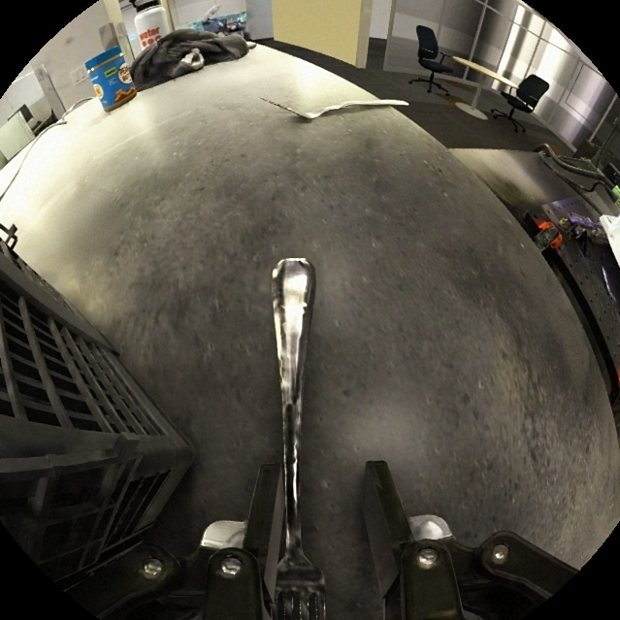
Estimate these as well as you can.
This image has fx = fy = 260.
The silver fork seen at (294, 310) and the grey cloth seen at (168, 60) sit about 59.1 centimetres from each other.
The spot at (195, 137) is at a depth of 18.3 centimetres.
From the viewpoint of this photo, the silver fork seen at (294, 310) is 11.0 centimetres away.
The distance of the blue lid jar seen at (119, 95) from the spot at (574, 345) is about 67.8 centimetres.
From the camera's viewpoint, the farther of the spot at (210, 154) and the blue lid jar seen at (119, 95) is the blue lid jar seen at (119, 95).
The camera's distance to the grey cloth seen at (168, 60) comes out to 28.2 centimetres.
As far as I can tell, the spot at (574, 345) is 10.4 centimetres from the camera.
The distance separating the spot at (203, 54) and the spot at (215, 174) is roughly 50.1 centimetres.
